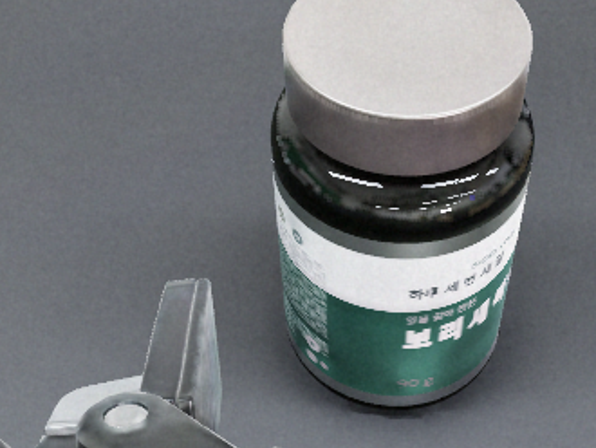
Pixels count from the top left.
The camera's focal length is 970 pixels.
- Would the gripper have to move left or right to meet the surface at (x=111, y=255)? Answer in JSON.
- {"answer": "left"}
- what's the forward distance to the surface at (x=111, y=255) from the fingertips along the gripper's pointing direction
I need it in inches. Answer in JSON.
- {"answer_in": 5.6}
